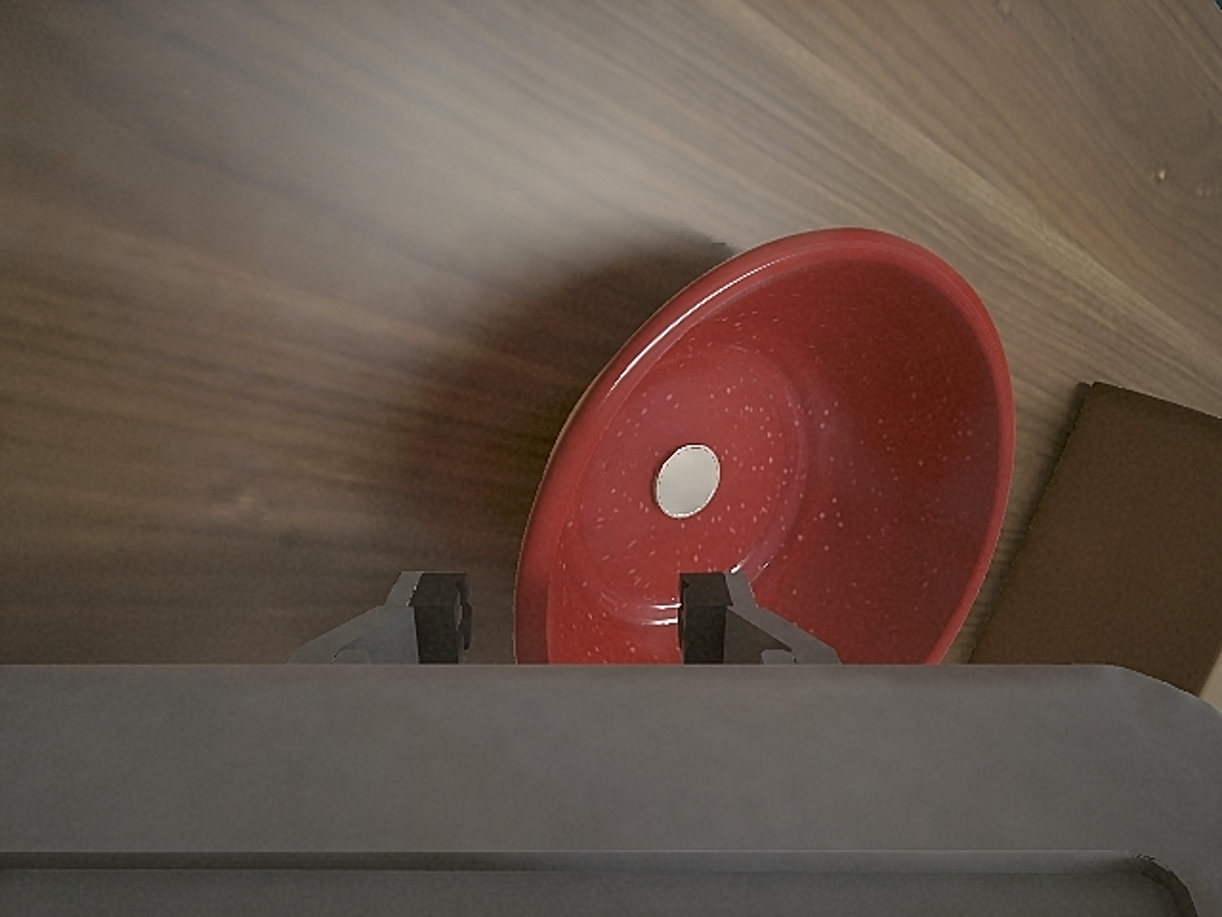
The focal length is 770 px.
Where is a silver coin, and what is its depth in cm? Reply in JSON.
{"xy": [690, 467], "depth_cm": 23.8}
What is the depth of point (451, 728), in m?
0.109
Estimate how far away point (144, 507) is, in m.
0.170
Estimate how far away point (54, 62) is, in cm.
14.0
